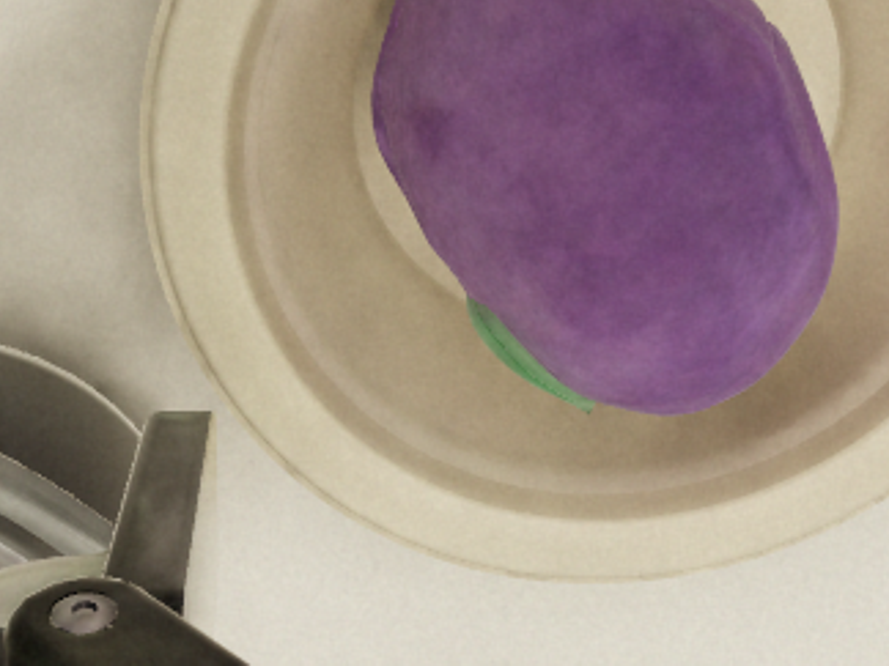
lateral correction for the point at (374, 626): 0.020 m left
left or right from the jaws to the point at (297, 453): left
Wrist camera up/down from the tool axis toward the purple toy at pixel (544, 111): up
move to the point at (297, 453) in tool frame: 0.035 m left, 0.040 m down, 0.078 m forward
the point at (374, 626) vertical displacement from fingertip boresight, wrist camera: 0.101 m down
